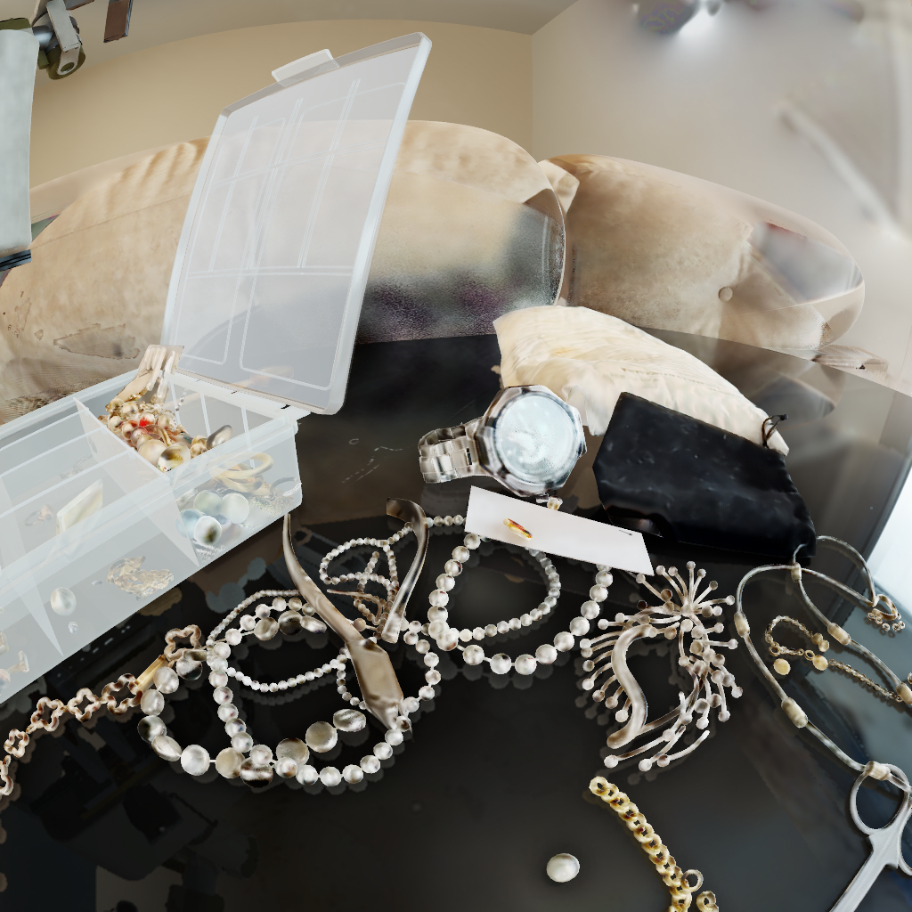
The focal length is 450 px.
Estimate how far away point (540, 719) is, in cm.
10.8
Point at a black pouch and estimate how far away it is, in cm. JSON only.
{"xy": [700, 486], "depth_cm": 17.6}
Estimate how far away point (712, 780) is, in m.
0.084
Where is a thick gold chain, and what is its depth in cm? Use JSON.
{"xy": [630, 818], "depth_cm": 7.7}
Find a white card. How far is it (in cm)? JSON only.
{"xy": [590, 548], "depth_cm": 16.0}
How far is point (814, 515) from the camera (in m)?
0.185
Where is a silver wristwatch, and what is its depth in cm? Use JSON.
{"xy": [529, 443], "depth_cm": 19.4}
